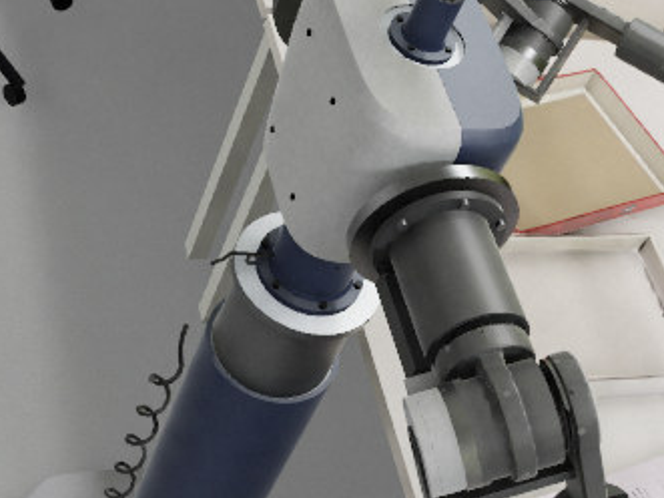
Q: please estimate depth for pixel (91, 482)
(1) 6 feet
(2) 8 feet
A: 2
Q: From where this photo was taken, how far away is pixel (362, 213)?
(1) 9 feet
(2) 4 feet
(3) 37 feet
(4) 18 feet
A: 2
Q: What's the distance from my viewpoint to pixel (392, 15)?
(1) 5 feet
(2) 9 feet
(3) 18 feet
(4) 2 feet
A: 1
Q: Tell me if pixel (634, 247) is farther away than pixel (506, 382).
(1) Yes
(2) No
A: 1
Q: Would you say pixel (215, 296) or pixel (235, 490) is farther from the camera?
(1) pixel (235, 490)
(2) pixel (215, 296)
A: 2
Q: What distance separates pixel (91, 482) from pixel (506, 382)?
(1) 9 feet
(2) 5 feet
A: 2
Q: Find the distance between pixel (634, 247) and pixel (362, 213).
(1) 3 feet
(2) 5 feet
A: 1
